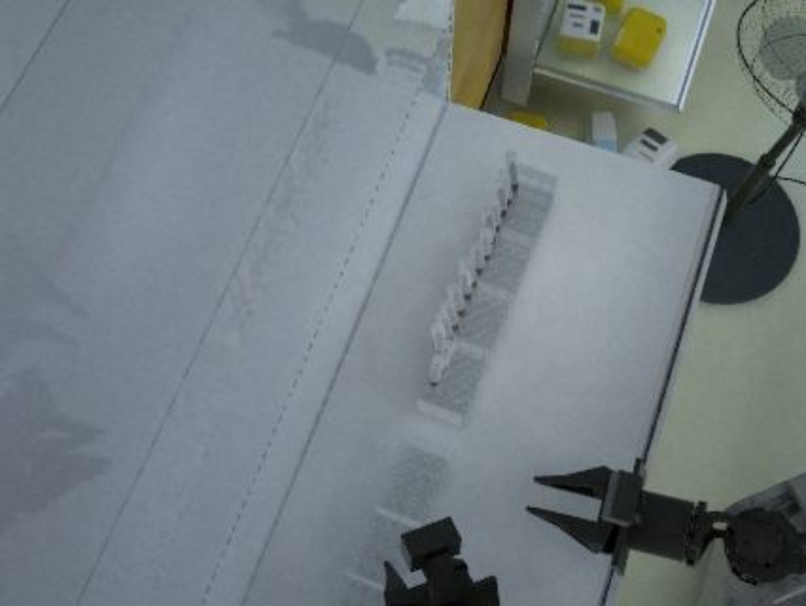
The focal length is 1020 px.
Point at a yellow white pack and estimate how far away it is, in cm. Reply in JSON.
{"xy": [585, 29], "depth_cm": 234.2}
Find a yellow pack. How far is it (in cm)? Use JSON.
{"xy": [648, 36], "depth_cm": 237.2}
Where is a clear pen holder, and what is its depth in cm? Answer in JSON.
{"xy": [538, 203], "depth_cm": 121.3}
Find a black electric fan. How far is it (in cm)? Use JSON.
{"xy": [765, 249], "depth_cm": 243.7}
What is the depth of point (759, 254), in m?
2.43
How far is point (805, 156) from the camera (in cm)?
256.9
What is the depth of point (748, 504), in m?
0.94
